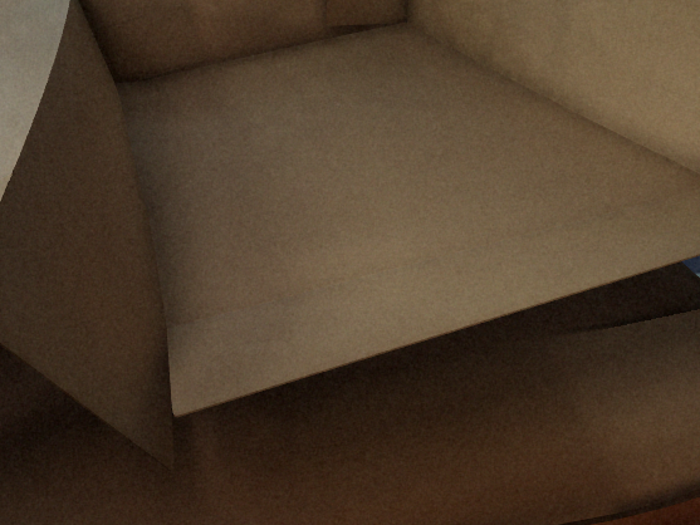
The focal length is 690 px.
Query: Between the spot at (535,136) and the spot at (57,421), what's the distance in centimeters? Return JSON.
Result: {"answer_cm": 20.1}
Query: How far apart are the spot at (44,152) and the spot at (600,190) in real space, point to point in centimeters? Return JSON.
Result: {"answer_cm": 17.1}
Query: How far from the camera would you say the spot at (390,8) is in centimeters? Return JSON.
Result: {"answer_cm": 42.4}
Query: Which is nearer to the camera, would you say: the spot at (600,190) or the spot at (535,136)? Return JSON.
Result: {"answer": "spot at (600,190)"}
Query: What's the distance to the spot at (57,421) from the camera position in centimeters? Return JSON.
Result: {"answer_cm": 17.9}
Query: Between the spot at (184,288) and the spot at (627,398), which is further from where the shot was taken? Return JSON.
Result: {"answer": "spot at (184,288)"}
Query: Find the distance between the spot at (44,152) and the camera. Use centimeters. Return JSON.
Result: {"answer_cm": 18.6}
